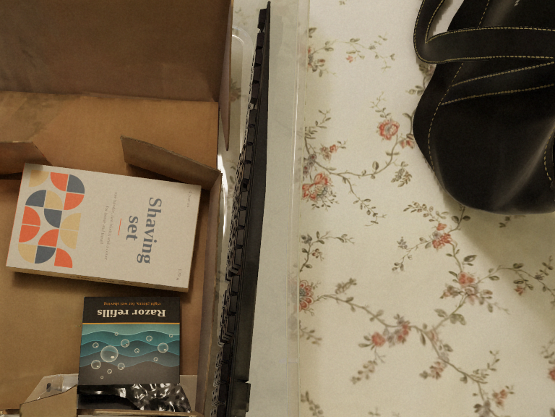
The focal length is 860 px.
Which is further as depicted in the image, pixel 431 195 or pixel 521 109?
pixel 431 195

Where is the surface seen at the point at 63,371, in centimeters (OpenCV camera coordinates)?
(-22.2, 16.9, 89.6)

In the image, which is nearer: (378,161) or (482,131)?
(482,131)

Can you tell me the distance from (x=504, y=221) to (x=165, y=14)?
0.427 metres

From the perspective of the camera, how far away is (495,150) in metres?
0.838

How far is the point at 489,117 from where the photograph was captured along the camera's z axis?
0.869 m

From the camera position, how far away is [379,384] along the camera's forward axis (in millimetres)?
904

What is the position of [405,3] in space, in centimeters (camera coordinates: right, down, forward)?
(15.0, -24.1, 102.0)

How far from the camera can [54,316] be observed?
0.910m

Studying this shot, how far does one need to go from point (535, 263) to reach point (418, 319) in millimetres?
145

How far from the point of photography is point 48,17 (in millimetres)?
873

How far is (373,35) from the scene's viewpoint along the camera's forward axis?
3.320ft

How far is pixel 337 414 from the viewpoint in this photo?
896mm

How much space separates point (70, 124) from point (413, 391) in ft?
1.537

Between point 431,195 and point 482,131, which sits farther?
point 431,195

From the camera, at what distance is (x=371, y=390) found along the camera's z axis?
903 millimetres

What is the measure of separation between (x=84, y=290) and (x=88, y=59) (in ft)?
0.801
